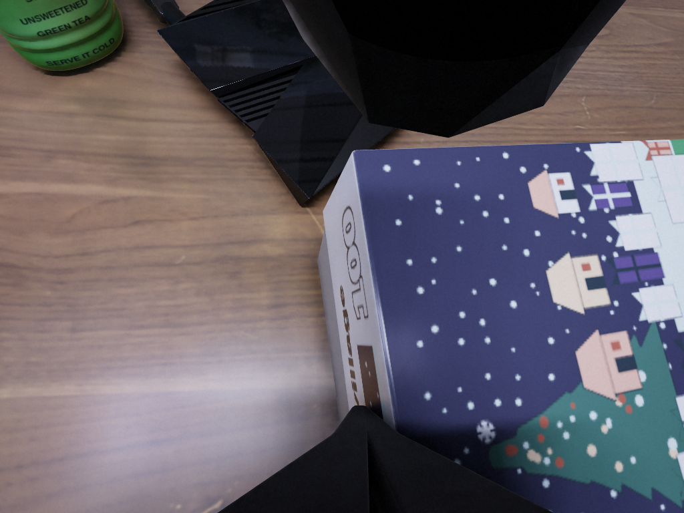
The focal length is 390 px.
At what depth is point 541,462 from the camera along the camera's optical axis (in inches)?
3.84

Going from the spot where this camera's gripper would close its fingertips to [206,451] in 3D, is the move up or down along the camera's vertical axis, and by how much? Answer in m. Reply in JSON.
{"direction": "down", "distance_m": 0.043}

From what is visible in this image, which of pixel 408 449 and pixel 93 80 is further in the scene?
pixel 93 80

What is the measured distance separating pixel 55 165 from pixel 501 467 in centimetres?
25.8

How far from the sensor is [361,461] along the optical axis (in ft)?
0.213

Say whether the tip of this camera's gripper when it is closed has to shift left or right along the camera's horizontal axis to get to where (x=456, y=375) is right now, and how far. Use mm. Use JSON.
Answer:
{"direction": "right", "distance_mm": 24}

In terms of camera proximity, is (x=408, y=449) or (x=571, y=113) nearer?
(x=408, y=449)

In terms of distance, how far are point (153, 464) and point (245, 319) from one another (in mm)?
78

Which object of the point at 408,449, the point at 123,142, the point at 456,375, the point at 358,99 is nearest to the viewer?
the point at 358,99

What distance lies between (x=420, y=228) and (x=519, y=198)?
0.033 meters

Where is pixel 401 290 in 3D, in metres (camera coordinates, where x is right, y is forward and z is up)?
(0.015, 0.100, -0.009)

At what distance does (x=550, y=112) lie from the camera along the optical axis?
0.900 ft

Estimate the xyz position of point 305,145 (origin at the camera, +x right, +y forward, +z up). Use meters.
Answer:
(-0.020, 0.214, 0.062)

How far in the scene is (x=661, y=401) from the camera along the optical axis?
10.9 cm

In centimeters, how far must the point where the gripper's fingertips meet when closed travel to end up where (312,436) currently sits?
8.9

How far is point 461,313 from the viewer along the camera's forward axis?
0.334 feet

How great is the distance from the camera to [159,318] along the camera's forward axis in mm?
202

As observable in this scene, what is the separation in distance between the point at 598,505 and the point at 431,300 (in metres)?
0.067

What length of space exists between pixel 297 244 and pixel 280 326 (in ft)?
0.158

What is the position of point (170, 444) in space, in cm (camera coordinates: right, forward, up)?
(-8.3, 18.6, -9.1)

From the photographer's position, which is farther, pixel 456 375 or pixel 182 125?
pixel 182 125

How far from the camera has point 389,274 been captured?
0.329ft

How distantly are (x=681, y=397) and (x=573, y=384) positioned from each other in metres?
0.036

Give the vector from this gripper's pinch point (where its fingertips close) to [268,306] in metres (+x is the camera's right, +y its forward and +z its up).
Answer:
(-0.045, 0.093, 0.024)

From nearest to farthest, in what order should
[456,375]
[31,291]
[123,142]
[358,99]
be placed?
1. [358,99]
2. [456,375]
3. [31,291]
4. [123,142]

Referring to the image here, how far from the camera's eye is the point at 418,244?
0.340 ft

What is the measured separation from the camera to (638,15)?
31.5cm
